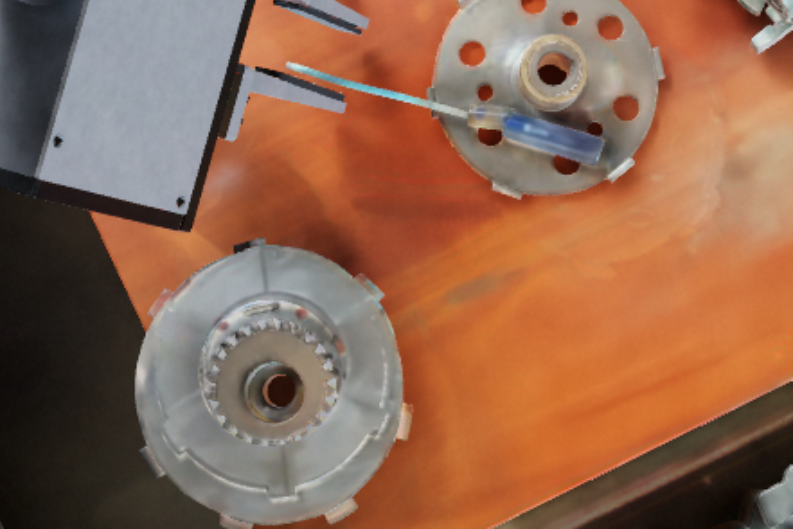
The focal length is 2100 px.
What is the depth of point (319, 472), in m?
0.766
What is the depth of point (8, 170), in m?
0.660
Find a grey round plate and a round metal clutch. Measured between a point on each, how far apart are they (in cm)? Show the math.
Grey round plate: at (601, 81), depth ≈ 81.5 cm
Round metal clutch: at (189, 324), depth ≈ 77.7 cm
Difference across the image ≈ 18.1 cm
Depth difference = 81.5 − 77.7 = 3.8 cm
Total distance = √(difference across the image² + depth difference²) = √(18.1² + 3.8²) = 18.5 cm
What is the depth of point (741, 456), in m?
0.864
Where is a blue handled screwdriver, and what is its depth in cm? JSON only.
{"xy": [549, 137], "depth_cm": 80.2}
